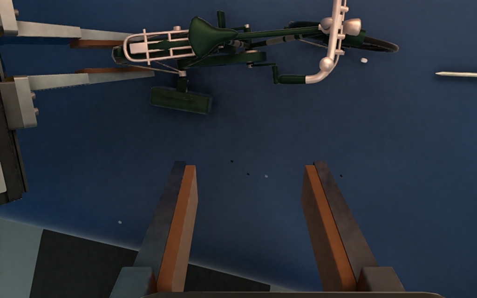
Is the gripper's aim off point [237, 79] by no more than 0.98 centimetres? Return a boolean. false
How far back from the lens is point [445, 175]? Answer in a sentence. The camera is separated from point [445, 175] by 27.9 centimetres.
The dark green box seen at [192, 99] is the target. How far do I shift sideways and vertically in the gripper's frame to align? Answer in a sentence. Aligning the claw with the dark green box seen at [192, 99] in the end effector's frame takes 3.6 centimetres to the left and 2.1 centimetres down.
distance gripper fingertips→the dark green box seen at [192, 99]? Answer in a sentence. The Euclidean distance from the gripper fingertips to the dark green box is 13.4 centimetres.
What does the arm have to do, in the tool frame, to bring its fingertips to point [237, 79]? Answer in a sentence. The fingertips will meet point [237, 79] after a gripper-frame move of 0.4 centimetres to the left, 2.0 centimetres down and 16.6 centimetres forward.
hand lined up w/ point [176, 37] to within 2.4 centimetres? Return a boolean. false
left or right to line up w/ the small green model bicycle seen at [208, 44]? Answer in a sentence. To center on the small green model bicycle, the arm must translate left.
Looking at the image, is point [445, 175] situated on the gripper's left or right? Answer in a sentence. To bring the tool in line with point [445, 175], nudge it right.
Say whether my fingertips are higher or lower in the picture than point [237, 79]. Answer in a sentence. The fingertips are lower in the picture.
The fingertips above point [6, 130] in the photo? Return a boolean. False.
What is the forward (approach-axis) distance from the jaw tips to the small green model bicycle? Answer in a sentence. For the fingertips to be even with the small green model bicycle, the arm must advance 7.7 centimetres.
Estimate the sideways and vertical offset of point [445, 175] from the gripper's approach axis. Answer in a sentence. To center point [445, 175] on the tool axis, the gripper moves 16.6 centimetres to the right and 9.2 centimetres down.
